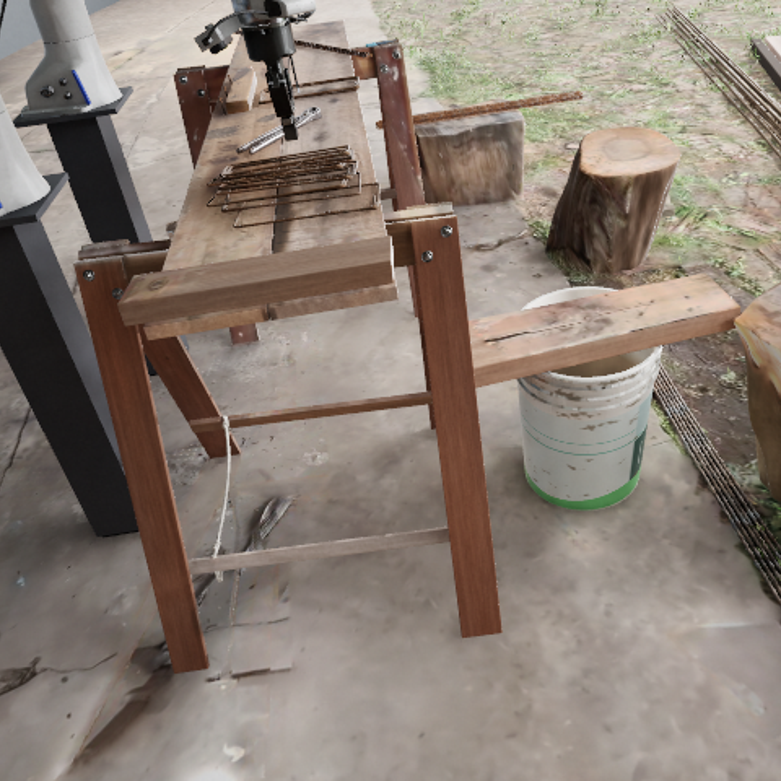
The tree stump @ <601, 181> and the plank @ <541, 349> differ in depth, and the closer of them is the plank.
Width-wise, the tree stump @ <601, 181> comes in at 0.32 m.
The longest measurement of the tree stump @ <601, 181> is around 0.47 m.
